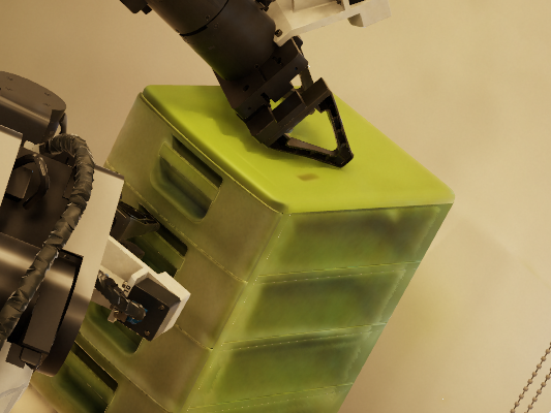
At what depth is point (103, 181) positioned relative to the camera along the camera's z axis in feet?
4.367

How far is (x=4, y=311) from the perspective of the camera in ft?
4.095

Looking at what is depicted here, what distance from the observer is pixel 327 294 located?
1.822 m

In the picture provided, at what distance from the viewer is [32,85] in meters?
1.610

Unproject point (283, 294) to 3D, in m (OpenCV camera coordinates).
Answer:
(0.006, 0.065, 1.777)

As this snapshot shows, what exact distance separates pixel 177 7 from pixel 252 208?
0.153m

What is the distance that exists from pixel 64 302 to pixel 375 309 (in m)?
0.642

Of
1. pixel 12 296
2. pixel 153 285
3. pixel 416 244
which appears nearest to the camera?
pixel 12 296

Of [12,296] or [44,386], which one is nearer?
[12,296]

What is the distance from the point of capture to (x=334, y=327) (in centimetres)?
186.2

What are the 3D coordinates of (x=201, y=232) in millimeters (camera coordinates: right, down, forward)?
(-53, 19, 1735)

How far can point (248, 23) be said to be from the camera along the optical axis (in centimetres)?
174.8

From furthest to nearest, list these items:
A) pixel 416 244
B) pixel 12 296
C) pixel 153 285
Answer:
pixel 416 244 > pixel 153 285 > pixel 12 296

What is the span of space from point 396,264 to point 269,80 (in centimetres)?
20.8

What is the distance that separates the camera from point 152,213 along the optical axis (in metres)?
1.762

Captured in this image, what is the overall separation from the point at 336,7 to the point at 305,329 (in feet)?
0.811

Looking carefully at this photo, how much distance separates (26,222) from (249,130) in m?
0.434

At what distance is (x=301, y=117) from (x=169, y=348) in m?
0.194

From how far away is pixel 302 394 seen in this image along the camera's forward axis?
1.889 metres

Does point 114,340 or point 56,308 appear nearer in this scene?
point 56,308

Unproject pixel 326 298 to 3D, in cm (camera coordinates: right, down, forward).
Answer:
(3.8, 7.0, 182.5)

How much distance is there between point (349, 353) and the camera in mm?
1905

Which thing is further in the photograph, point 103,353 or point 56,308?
point 103,353
